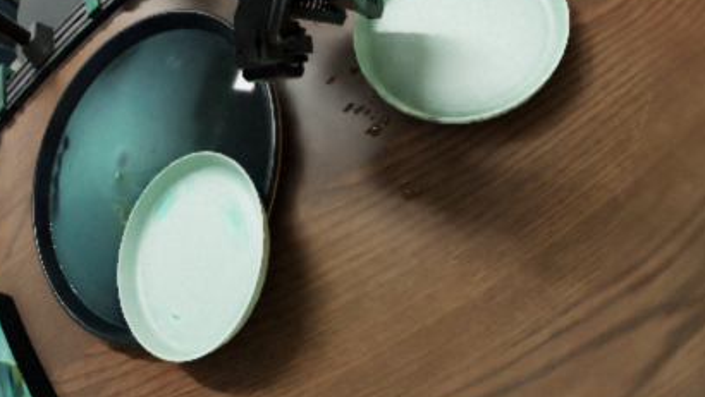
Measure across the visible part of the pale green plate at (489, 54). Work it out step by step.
True size: about 18.6 cm
Edges: (354, 29), (568, 29)
Apparent size = 568 - 354 = 214 px
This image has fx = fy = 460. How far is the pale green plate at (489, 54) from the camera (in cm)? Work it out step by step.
Depth = focal length * true size / apparent size = 460 * 18.6 / 214 = 40.0 cm
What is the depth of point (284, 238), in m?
0.372
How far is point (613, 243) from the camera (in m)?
0.323
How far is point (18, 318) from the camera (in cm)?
39.1
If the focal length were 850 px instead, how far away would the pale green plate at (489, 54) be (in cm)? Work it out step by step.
Depth = focal length * true size / apparent size = 850 * 18.6 / 214 = 73.9 cm
